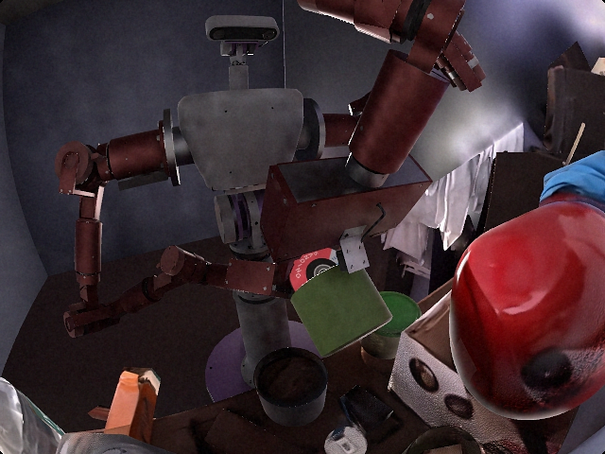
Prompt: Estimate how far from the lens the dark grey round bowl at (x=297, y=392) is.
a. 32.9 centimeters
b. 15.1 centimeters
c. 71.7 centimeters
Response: a

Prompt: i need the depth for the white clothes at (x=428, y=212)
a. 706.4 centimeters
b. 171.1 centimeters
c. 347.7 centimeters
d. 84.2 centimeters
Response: d

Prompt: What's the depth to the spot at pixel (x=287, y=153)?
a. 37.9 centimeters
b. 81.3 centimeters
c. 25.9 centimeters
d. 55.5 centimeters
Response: d

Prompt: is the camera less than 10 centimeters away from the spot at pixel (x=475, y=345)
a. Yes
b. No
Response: b

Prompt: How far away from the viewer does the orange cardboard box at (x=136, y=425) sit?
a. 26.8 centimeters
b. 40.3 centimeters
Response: a

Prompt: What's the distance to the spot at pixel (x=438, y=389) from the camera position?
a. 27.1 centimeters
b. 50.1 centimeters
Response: a

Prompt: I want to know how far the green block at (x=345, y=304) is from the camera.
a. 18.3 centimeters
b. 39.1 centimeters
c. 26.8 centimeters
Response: c

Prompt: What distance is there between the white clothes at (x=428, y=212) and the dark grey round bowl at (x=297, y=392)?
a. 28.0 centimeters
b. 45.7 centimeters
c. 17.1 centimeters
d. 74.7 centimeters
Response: d

